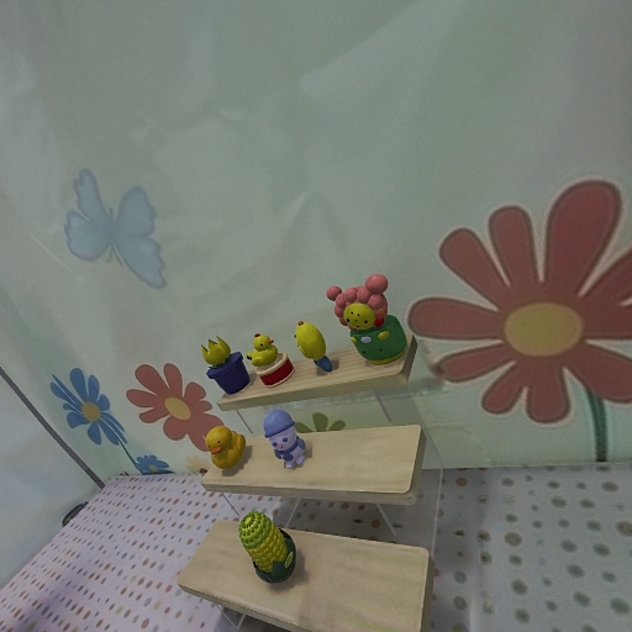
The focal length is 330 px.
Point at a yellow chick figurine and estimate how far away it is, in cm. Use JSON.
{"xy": [278, 372], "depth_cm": 29.3}
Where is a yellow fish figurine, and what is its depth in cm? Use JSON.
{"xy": [306, 343], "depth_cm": 26.3}
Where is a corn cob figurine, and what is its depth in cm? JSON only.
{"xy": [280, 562], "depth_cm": 21.1}
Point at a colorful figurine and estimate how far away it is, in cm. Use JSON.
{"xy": [354, 310], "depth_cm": 22.7}
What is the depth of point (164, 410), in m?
0.460
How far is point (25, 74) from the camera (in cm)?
27.0
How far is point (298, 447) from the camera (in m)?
0.254
